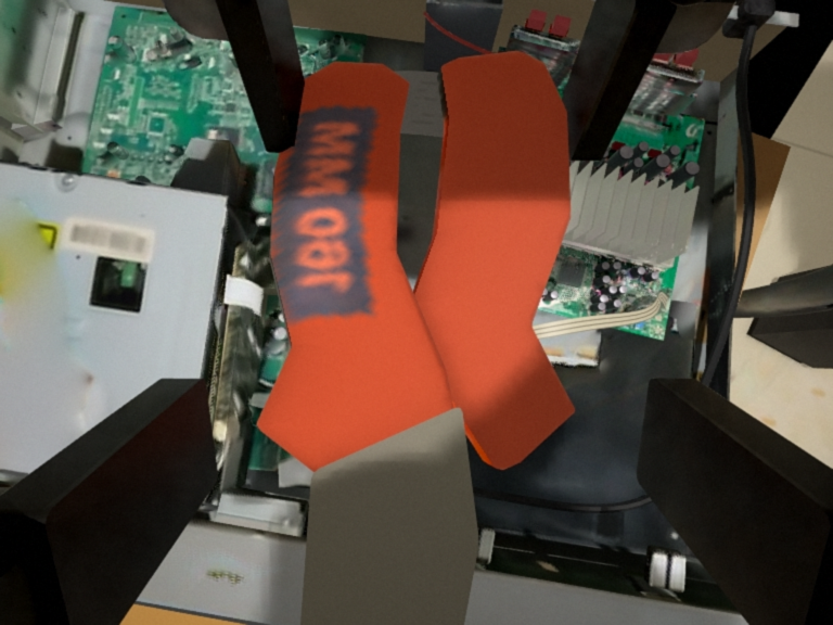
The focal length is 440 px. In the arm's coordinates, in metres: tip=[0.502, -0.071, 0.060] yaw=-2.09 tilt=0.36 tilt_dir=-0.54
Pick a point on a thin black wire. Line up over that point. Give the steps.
Thin black wire: pixel (743, 101)
Where the gripper would land: (417, 377)
Error right in the image ≈ 0.168 m
Error up in the image ≈ 0.143 m
Image right, in the arm's axes = (cos(yaw), sin(yaw)) = (cos(-2.09), sin(-2.09)) = (-0.496, -0.868)
Image up, in the arm's axes = (-sin(yaw), cos(yaw)) = (0.868, -0.496)
Move = error right × image right + error up × image up = 0.168 × (-0.496, -0.868) + 0.143 × (0.868, -0.496) = (0.041, -0.217) m
Goal = tip + move = (0.502, -0.071) + (0.041, -0.217) = (0.543, -0.288) m
Length of the move = √(0.041² + (-0.217)²) = 0.221 m
Lined up already (within 0.02 m)? 0.221 ≥ 0.02, so no
